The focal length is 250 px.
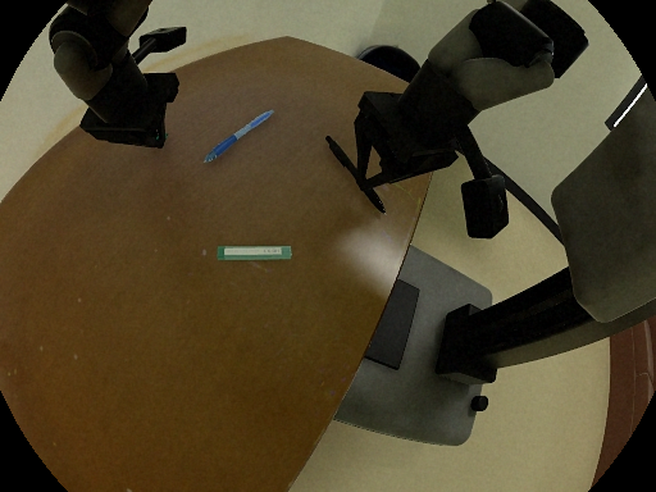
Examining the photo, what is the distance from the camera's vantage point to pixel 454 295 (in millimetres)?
576

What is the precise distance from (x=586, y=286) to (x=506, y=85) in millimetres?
183

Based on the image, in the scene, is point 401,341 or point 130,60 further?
point 401,341

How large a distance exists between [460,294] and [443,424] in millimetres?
337

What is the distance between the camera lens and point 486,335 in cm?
38.5

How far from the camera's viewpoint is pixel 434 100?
0.139 metres

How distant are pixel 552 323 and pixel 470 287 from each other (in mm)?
378

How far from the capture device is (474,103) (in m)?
0.126

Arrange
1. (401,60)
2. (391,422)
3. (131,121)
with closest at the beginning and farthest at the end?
1. (131,121)
2. (391,422)
3. (401,60)

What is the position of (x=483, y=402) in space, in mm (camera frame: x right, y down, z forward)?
(365, 368, 415)

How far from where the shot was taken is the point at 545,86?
0.097 metres

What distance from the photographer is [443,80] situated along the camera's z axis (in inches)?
4.95

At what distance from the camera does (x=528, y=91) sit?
0.347ft

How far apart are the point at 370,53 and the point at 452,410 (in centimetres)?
149.3

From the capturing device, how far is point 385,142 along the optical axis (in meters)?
0.179

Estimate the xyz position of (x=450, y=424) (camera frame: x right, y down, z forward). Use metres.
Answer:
(0.275, 0.402, 0.405)

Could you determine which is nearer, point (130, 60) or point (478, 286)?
point (130, 60)
